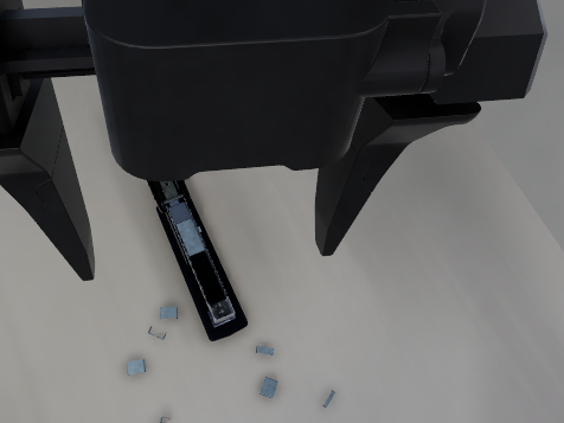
the surface at (167, 5)-the surface at (300, 165) closer to camera ... the surface at (167, 5)
direct distance the black stapler at (205, 271)–the surface at (300, 165) ... 32.3 cm
distance camera to the black stapler at (205, 271) ... 41.8 cm
Distance (the surface at (167, 5), the surface at (76, 58)) ... 6.9 cm
viewer distance to the surface at (365, 38) ... 8.5 cm
the surface at (306, 127) to the surface at (365, 38) straight line ... 1.9 cm
nearest to cam (the surface at (171, 42)|the surface at (76, 58)) ... the surface at (171, 42)
3D dist the surface at (138, 8) to the surface at (171, 42) ... 0.9 cm
